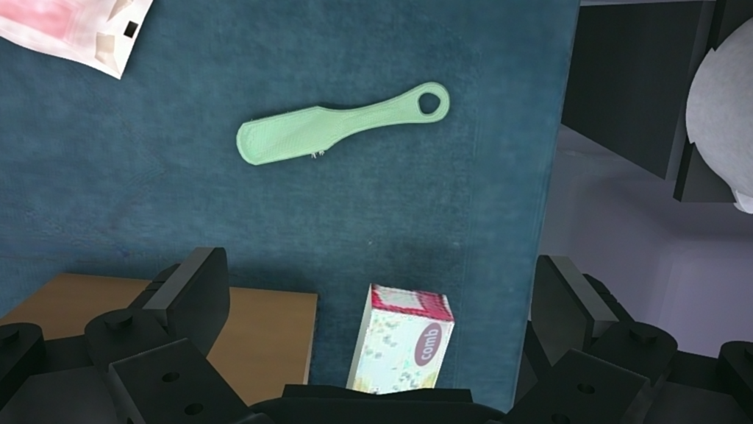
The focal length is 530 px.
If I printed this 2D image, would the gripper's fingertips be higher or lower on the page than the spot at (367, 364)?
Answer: Higher.
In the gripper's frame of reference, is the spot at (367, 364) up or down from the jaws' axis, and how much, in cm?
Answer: Down by 15.9 cm.
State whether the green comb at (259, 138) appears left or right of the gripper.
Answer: Left.
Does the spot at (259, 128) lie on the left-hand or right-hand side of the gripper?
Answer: Left.
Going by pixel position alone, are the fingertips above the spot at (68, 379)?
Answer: Yes.
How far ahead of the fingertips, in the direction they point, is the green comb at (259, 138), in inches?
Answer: 10.1 in.
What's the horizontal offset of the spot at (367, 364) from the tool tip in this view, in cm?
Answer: Left by 1.1 cm.
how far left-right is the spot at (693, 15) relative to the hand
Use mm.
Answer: Right by 237 mm.
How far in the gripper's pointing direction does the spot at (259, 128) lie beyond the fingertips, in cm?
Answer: 25.7 cm.
